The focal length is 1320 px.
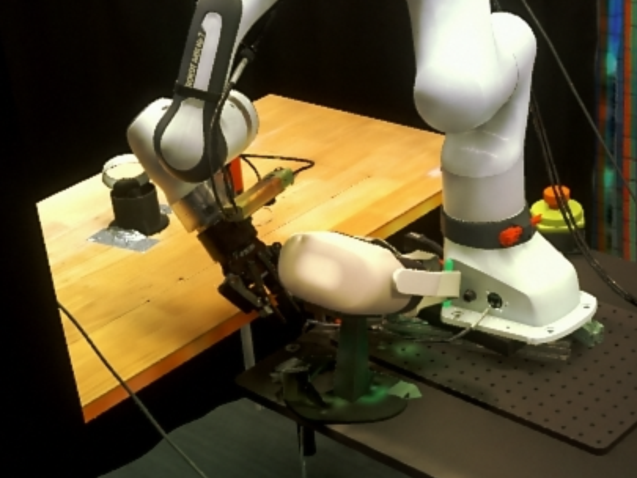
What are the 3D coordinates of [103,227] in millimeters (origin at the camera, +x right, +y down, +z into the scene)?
(-372, -20, 2276)

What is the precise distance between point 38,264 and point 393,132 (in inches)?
51.24

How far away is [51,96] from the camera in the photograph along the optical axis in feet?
8.832

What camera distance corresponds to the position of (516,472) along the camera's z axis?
159.7 cm

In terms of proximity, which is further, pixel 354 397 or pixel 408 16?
pixel 408 16

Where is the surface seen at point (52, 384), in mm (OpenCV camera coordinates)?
(-285, 156, 1410)

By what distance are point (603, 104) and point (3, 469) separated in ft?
4.802

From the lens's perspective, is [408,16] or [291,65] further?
[291,65]

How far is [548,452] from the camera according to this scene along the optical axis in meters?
1.628

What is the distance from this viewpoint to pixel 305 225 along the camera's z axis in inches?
87.20

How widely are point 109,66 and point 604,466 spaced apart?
157.2cm

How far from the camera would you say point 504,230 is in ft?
5.787

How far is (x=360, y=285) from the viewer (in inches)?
64.79

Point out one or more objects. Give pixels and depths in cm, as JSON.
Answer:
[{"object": "silver tape strip", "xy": [128, 236], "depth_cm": 222.2}, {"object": "white vr headset", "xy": [324, 274], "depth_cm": 166.9}]

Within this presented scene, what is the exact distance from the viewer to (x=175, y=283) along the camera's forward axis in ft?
6.785

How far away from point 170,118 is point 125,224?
55.8 cm

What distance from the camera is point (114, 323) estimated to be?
197.2cm

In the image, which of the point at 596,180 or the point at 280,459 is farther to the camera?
the point at 280,459
